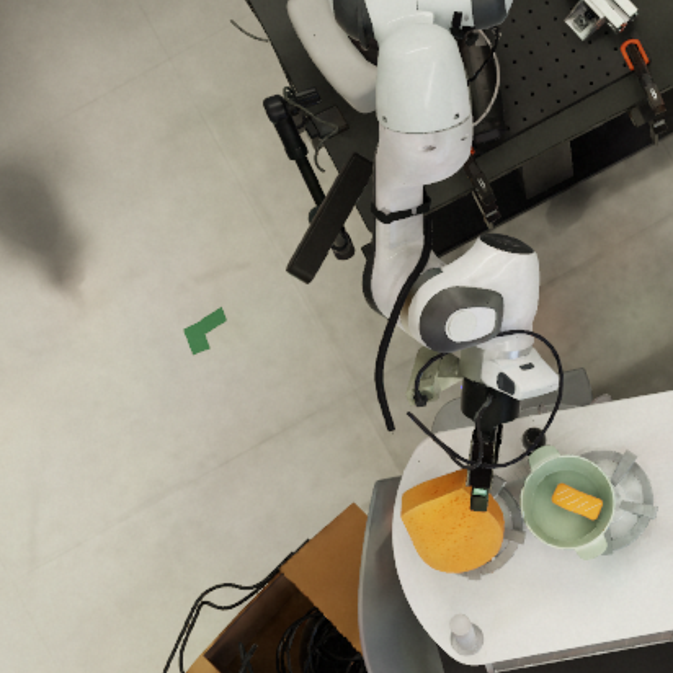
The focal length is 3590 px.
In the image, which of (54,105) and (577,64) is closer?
(577,64)

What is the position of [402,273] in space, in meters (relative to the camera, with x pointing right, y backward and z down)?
(0.080, -4.338, -0.076)

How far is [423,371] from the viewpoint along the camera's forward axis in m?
4.403

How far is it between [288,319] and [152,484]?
330 mm

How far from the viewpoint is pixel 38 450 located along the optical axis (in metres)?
5.558

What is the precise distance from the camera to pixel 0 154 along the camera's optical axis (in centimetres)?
563.3

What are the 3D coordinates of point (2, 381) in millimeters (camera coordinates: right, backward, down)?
(-519, -5579, 70)

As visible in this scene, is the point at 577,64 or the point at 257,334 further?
the point at 257,334

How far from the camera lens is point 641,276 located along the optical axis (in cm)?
552.6

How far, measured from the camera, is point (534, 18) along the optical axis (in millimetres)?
4827

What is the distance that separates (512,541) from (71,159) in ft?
4.404

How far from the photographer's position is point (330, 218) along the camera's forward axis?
443.6cm

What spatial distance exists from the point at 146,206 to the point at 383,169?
1390 mm

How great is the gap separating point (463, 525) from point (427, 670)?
349 millimetres

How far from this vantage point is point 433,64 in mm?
4136

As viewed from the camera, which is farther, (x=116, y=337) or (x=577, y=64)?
(x=116, y=337)

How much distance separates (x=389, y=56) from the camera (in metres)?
4.147

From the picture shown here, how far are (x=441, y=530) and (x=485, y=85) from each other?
2.109ft

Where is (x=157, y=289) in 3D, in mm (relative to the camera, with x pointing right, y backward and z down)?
(-278, -5581, -72)

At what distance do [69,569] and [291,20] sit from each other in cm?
116.9

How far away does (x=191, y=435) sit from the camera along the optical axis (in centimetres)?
554.3
